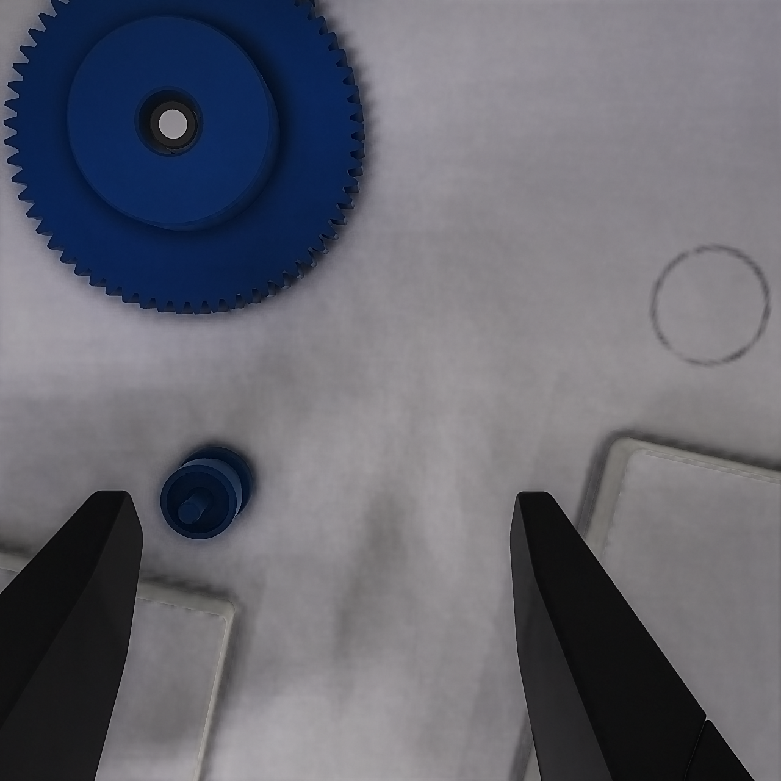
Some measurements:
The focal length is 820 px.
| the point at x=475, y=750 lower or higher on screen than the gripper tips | lower |
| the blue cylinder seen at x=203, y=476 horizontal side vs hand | left |
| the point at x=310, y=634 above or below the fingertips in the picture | below |
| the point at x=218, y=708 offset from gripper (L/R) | 2.6 cm left |
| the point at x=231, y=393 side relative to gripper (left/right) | left |
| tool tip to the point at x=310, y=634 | 6.5 cm |
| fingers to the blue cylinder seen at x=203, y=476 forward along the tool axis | 2.8 cm |
